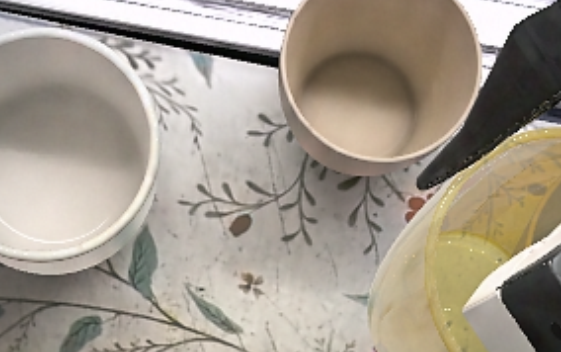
At what distance from the camera does the beige cup at (364,62) appear? Tell me briefly. Looks like 856 mm.
Camera distance of the white mug at (0,143)? Tell me briefly. The depth is 837 mm.
Which of the two, the surface at (26,46) or the surface at (490,313), is further from the camera? Tell me briefly. The farther one is the surface at (26,46).
how far away is the beige cup at (364,62) from the white mug at (0,143)
Tell me briefly. About 160 mm.
the depth at the surface at (376,44)? Tell me briefly. 847 mm or so.
Please give distance of the surface at (305,50) from the surface at (431,46). Tell me briefly. approx 53 mm
